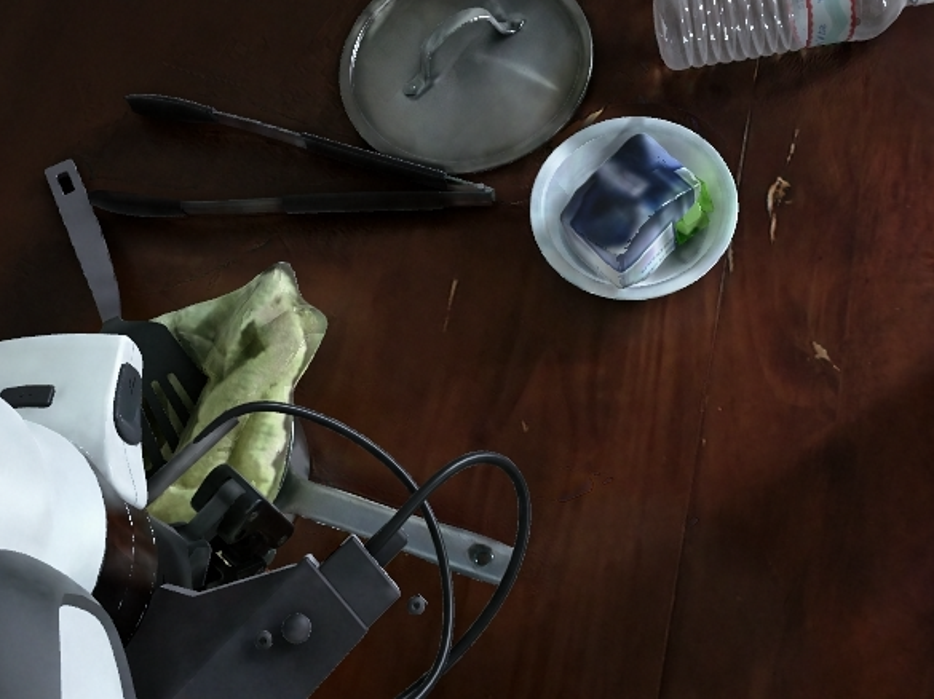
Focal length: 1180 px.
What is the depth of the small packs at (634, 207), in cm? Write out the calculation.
Actual size ≈ 9.0 cm
Endpoints: (585, 264), (676, 160)
Apparent size = sqrt((676 - 585)^2 + (264 - 160)^2) = 138 px
Distance from the camera = focal length * actual size / apparent size = 1180 * 9.0 / 138 = 77.0 cm
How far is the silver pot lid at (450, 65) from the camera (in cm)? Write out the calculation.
Actual size ≈ 19.3 cm
Endpoints: (340, 65), (591, 65)
Apparent size = 591 - 340 = 251 px
Distance from the camera = focal length * actual size / apparent size = 1180 * 19.3 / 251 = 90.7 cm
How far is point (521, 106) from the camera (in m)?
0.867
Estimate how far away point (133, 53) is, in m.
0.949
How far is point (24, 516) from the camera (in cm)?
33.4
